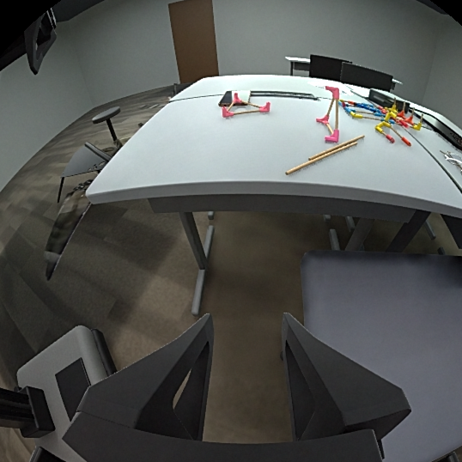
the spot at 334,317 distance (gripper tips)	0.291 meters.
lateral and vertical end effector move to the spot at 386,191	Right by 0.191 meters and up by 0.055 meters.
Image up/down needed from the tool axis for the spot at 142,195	Up.
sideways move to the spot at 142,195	Left by 0.154 meters.
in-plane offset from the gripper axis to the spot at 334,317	Right by 0.149 meters and down by 0.162 meters.
